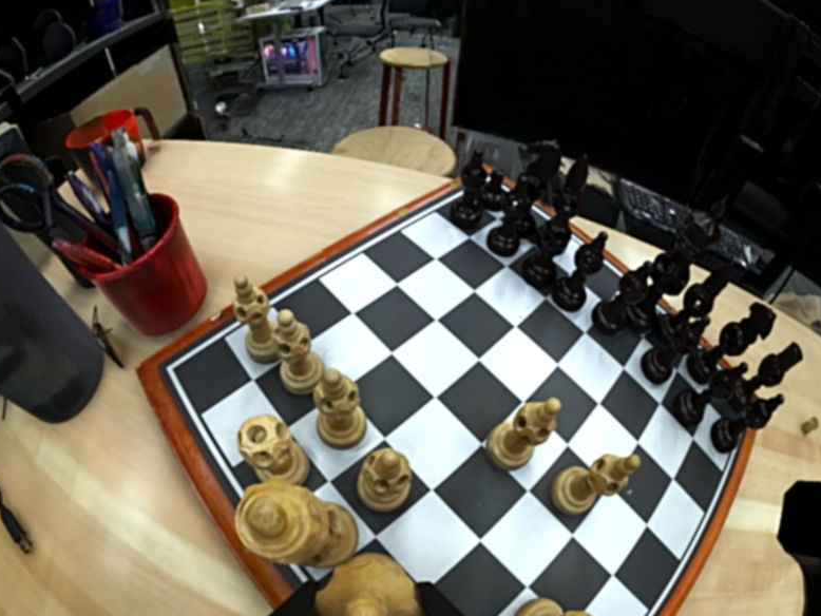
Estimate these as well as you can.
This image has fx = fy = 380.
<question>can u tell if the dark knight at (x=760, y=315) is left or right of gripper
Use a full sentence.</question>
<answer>With the gripper as reference, the dark knight at (x=760, y=315) sits to the right.</answer>
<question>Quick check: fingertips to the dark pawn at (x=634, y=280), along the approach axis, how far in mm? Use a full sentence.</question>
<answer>Looking down the gripper's axis, the fingertips are behind the dark pawn at (x=634, y=280) by 118 mm.</answer>
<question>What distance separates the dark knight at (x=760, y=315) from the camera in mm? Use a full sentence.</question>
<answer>The dark knight at (x=760, y=315) sits 160 mm from the camera.</answer>
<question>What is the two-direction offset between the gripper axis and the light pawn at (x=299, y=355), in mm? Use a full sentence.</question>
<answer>Aligning the claw with the light pawn at (x=299, y=355) in gripper coordinates takes 36 mm to the left and 61 mm up.</answer>
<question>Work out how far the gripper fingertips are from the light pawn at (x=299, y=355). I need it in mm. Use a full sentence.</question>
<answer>Distance from the claw tips to the light pawn at (x=299, y=355) is estimated at 123 mm.</answer>
